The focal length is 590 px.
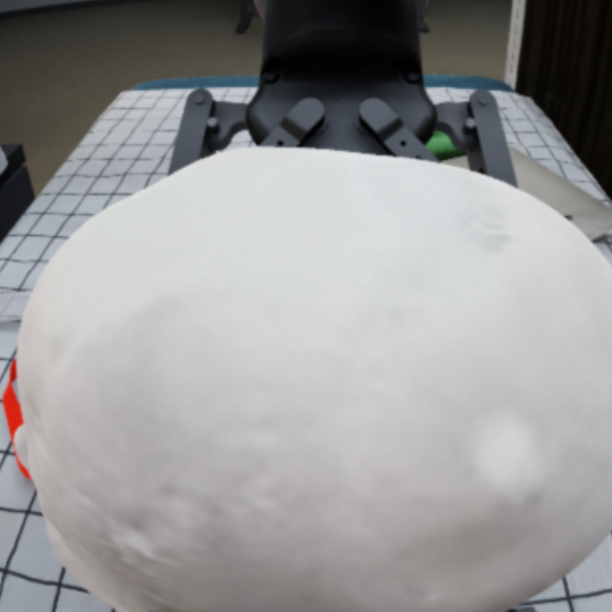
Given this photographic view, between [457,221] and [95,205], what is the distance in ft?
2.06

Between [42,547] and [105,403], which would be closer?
[105,403]

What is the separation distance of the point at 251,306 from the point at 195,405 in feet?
0.06

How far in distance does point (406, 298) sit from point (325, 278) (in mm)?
15

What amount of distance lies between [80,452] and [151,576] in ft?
0.12

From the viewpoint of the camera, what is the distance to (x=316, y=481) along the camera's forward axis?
0.316ft

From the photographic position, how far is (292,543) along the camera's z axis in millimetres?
101

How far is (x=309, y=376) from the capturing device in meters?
0.10

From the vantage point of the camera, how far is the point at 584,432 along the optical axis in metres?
0.10

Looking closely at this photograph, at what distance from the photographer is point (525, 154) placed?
704 millimetres

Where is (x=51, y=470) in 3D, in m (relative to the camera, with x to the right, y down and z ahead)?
(-0.054, 0.036, 0.115)

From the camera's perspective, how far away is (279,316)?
0.10 m

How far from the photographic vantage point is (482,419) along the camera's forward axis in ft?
0.32

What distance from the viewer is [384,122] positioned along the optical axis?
0.746ft

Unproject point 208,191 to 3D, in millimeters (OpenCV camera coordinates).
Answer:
(-21, -24, 124)

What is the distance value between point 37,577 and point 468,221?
34.5 cm

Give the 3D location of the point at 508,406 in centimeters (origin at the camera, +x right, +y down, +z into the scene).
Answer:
(3.5, 1.8, 9.9)

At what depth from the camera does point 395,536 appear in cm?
10.1
